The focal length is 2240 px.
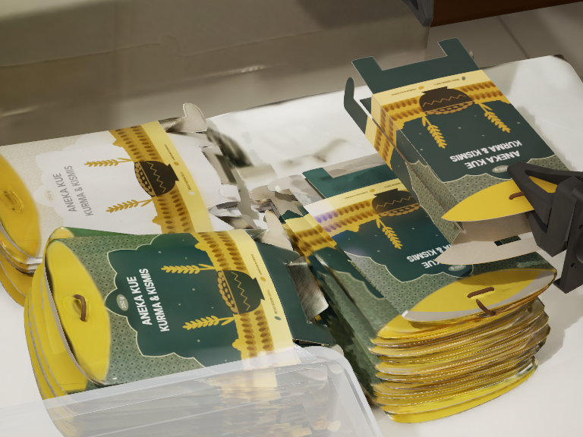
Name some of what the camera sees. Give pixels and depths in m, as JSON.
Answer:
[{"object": "flattened packaging box", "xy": [508, 306], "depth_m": 1.871}]

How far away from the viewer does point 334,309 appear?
193.7 cm

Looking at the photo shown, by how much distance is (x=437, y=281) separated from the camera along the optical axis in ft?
6.165

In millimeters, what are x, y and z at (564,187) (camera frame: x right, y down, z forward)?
(214, -24, 1761)

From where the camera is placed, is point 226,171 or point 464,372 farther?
point 226,171

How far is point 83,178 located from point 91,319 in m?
0.266

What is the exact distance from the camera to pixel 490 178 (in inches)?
72.32

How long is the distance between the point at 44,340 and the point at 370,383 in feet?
0.947

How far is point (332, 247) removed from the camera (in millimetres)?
1945

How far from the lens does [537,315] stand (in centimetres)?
191.7

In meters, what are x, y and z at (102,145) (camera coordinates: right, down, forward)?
(-0.172, -0.067, 2.048)

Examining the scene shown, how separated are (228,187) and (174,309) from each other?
0.243 meters

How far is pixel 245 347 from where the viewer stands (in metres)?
1.790

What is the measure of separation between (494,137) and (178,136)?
332 millimetres

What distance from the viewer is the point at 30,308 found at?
5.934 ft

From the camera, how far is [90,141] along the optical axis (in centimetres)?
205.1

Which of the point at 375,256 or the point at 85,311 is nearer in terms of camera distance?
the point at 85,311

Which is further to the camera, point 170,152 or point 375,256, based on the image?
point 170,152
